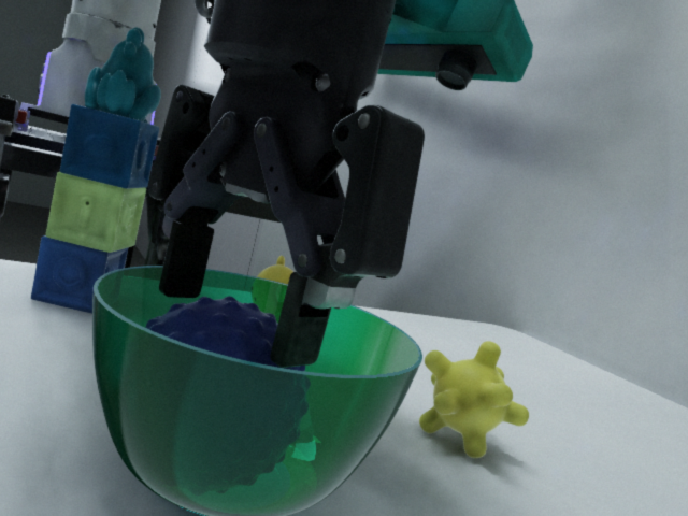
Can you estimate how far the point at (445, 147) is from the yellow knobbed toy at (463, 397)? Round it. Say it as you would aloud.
Eighty-two centimetres.
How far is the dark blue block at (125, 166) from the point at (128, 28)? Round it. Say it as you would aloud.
Forty centimetres.
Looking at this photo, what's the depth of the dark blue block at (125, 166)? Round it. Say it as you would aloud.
Forty-two centimetres.
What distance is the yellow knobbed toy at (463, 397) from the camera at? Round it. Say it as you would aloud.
Thirty-six centimetres.
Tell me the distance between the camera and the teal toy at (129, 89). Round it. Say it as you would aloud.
Forty-one centimetres.
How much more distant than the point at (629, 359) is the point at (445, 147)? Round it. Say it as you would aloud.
Thirty-eight centimetres.
